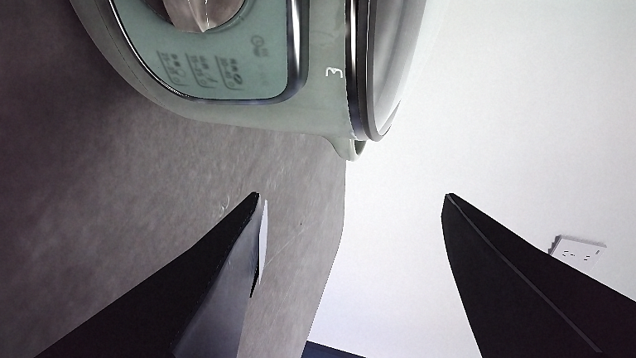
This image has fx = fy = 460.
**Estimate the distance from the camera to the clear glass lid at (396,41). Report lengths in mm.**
174 mm

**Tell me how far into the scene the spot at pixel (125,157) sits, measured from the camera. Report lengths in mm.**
269 mm

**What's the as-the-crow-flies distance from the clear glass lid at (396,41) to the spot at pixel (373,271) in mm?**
1132 mm

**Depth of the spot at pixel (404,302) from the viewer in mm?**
1319 mm

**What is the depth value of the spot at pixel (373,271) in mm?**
1259 mm

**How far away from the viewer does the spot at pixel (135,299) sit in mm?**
89 mm

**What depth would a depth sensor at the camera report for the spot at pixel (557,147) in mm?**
823 mm

